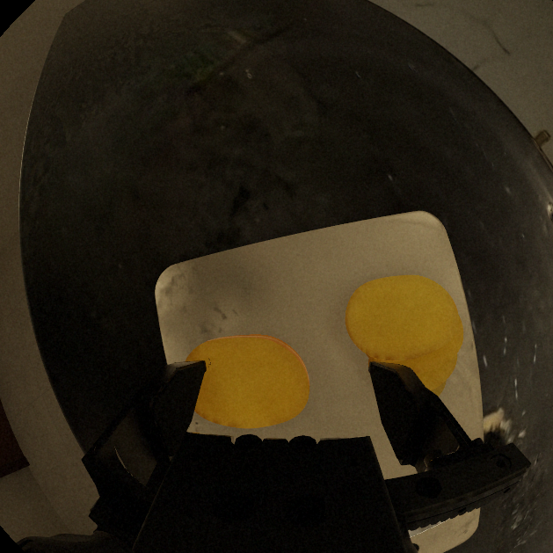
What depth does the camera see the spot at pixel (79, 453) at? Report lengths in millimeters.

936 mm.

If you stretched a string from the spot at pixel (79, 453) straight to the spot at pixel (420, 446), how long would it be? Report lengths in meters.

1.71 m.

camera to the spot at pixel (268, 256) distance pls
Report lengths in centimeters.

16 cm.

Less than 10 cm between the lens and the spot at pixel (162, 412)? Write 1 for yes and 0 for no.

1

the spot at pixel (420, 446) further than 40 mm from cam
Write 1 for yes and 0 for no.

1

